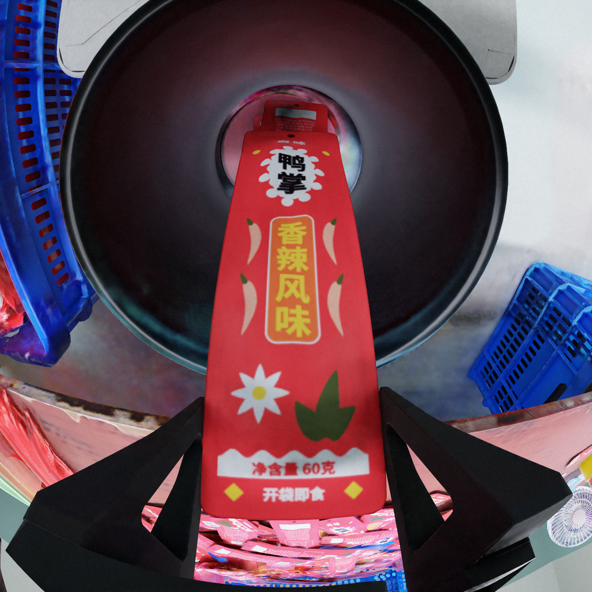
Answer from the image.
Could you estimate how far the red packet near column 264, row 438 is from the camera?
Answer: 9.2 centimeters.
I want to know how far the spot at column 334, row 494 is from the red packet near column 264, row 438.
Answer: 3.4 centimeters.
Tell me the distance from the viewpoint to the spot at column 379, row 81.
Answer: 17.4 centimeters.
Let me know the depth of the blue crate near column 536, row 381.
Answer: 50.1 centimeters.
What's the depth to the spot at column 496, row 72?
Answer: 19.0 centimeters.
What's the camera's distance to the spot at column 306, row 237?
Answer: 13.8 centimeters.
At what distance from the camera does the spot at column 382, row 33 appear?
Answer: 10.7 centimeters.
